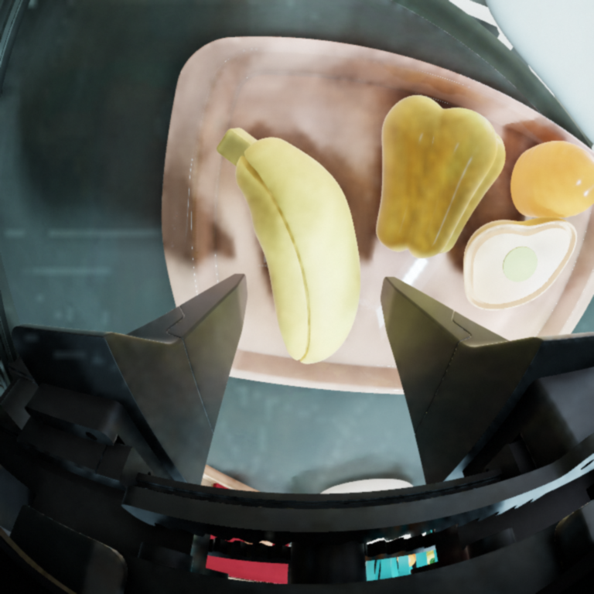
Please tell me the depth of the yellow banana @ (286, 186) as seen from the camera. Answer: 7.7 centimeters
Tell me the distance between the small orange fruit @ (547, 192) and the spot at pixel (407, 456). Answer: 22.3 centimeters
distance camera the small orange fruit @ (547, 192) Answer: 7.5 centimeters
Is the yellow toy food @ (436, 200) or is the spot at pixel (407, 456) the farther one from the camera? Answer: the spot at pixel (407, 456)
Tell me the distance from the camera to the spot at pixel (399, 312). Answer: 9.0 centimeters
